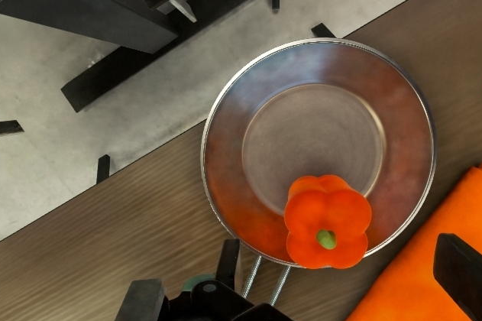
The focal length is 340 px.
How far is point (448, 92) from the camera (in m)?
0.21
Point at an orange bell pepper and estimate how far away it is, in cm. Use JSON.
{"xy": [326, 216], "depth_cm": 17.3}
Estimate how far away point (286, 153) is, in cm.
22.3
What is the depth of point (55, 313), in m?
0.27
